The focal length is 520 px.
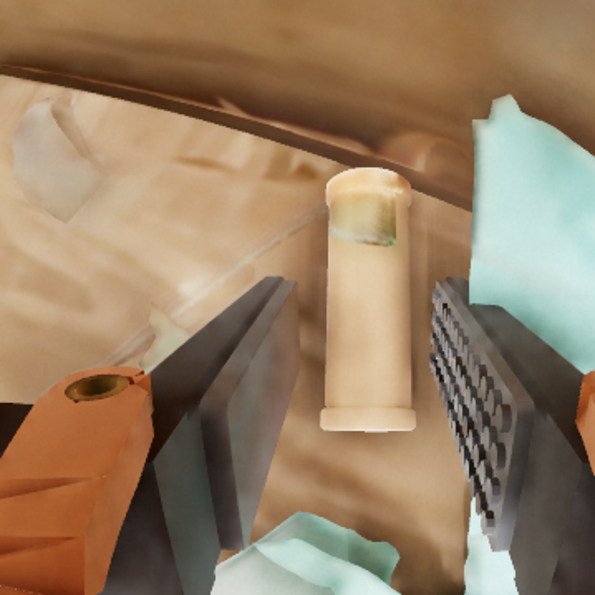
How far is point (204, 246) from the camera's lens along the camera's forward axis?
0.143 meters

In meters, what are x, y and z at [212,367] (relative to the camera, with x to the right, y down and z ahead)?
(-0.010, 0.008, 0.061)

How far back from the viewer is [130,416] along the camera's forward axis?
0.123 feet

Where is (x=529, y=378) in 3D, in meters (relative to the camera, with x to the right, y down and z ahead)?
(0.026, 0.009, 0.053)

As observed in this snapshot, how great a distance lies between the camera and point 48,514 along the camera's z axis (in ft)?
0.083

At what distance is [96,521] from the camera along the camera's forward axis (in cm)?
2.6

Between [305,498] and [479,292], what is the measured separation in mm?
67

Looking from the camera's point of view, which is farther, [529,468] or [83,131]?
[83,131]

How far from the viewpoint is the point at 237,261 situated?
0.458 ft

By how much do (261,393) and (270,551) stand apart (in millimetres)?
50

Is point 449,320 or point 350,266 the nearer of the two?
point 449,320

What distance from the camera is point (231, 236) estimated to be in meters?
0.142

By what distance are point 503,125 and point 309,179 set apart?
63 mm

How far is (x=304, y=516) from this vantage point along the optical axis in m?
0.112

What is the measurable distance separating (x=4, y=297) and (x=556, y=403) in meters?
0.163

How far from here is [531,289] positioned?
0.082 m

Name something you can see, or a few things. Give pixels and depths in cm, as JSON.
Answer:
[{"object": "small sheer scrap", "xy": [50, 179], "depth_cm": 16.0}, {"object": "light turquoise strip", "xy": [549, 183], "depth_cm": 8.4}, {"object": "tan thread spool", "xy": [373, 315], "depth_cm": 10.7}]

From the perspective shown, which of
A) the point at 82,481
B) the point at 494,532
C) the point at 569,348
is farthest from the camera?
the point at 569,348
